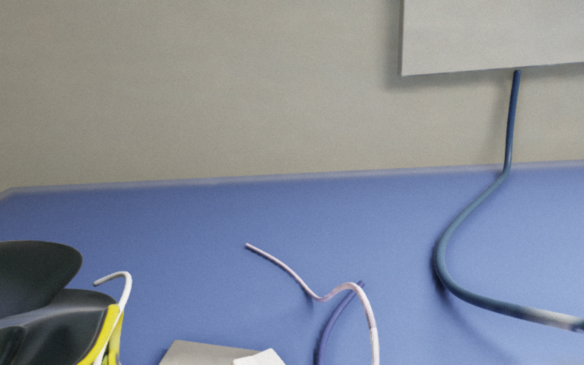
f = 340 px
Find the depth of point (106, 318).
Approximately 12.6 cm.
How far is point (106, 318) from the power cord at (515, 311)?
Approximately 18.4 cm.
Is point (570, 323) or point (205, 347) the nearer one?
Point (570, 323).
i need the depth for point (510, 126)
Approximately 36.7 cm.
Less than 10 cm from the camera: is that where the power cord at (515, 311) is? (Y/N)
N.
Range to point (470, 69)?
Approximately 34.7 cm.
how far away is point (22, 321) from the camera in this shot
Approximately 13.7 cm.
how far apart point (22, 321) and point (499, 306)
Approximately 21.9 cm.
